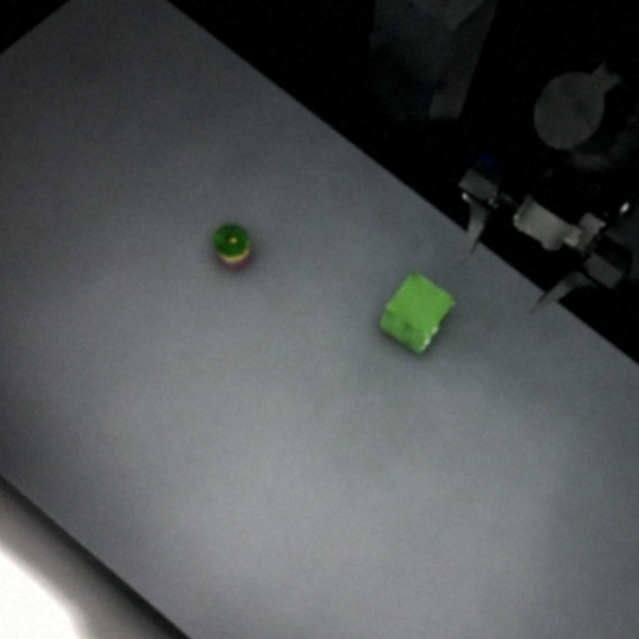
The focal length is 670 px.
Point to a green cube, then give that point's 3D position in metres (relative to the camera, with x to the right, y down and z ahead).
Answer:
[426, 306], at (0.126, -0.014, 0.793)

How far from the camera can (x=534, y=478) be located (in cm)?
77.9

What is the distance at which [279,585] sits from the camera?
0.724 meters

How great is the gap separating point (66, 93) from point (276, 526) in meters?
0.640

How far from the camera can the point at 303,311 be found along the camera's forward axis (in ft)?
2.791

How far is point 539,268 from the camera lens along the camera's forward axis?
1462 millimetres

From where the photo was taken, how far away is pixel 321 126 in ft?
3.133

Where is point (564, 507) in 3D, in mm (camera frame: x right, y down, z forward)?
(292, 223, 767)

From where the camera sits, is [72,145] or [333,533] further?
[72,145]

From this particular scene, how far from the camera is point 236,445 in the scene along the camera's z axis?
30.84 inches

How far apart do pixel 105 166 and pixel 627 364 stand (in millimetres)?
718

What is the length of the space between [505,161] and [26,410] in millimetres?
1180

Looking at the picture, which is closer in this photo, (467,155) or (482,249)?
(482,249)

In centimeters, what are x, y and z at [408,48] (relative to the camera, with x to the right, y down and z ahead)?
(14.4, -42.7, 112.0)

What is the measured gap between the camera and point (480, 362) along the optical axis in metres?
0.833

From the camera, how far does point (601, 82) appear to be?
528 millimetres

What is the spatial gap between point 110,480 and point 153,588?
0.131 meters

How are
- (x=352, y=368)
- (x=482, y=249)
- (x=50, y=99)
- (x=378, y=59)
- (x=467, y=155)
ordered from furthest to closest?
(x=467, y=155) → (x=378, y=59) → (x=50, y=99) → (x=482, y=249) → (x=352, y=368)
